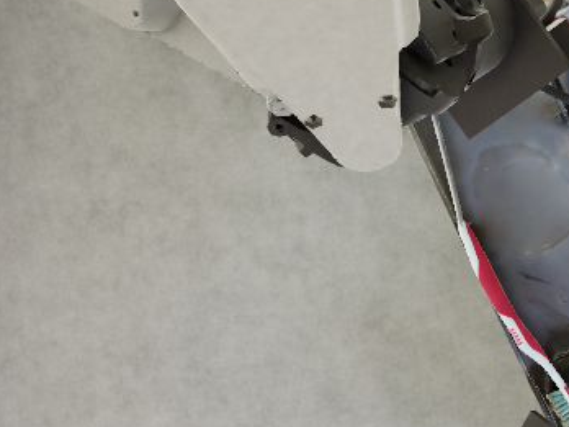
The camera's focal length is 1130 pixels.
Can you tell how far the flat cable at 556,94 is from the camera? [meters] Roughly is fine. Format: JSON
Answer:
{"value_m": 0.72}
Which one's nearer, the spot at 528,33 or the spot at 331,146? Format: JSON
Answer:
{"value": "spot at 331,146"}
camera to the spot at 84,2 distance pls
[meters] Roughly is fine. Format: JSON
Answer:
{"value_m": 1.85}
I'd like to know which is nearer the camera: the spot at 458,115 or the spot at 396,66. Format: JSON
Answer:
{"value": "spot at 396,66"}
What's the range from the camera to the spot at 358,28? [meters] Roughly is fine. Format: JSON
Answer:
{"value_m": 0.41}
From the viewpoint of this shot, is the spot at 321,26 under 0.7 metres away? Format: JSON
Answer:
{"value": true}
